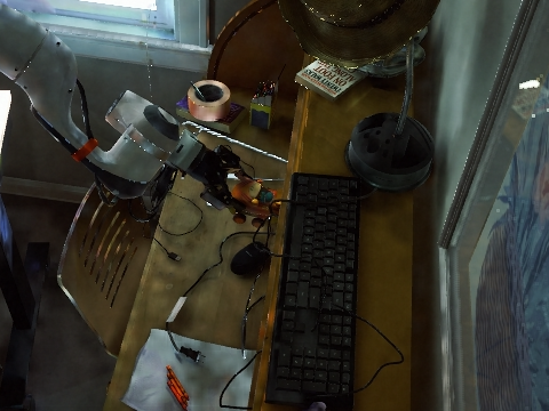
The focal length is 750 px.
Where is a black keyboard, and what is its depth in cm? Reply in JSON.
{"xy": [288, 376], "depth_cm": 111.0}
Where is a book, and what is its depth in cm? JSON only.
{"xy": [321, 74], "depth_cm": 157.3}
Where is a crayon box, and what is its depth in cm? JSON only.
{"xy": [267, 106], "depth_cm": 202.3}
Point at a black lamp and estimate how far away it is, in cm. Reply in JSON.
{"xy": [376, 155], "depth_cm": 135.5}
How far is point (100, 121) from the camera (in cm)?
246.9
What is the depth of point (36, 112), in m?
1.332
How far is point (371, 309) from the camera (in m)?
1.213
